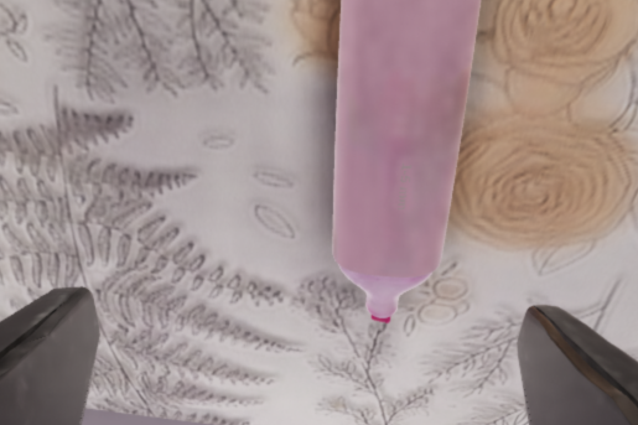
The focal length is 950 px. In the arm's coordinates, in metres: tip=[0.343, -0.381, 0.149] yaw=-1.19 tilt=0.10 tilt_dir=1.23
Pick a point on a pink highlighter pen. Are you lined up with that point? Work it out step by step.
Pink highlighter pen: at (405, 172)
Where the gripper would land: (332, 62)
Error right in the picture ≈ 0.015 m
Error up in the picture ≈ -0.013 m
Picture right, in the arm's axes = (cos(yaw), sin(yaw)) = (cos(-1.19), sin(-1.19)) = (0.372, -0.928)
Picture up, in the arm's axes = (-sin(yaw), cos(yaw)) = (0.928, 0.372)
Move = error right × picture right + error up × picture up = 0.015 × (0.372, -0.928) + (-0.013) × (0.928, 0.372) = (-0.006, -0.019) m
Target = tip + move = (0.343, -0.381) + (-0.006, -0.019) = (0.337, -0.400) m
Length of the move = √((-0.006)² + (-0.019)²) = 0.01992 m
Lined up (within 0.02 m)? 0.01992 < 0.02, so yes
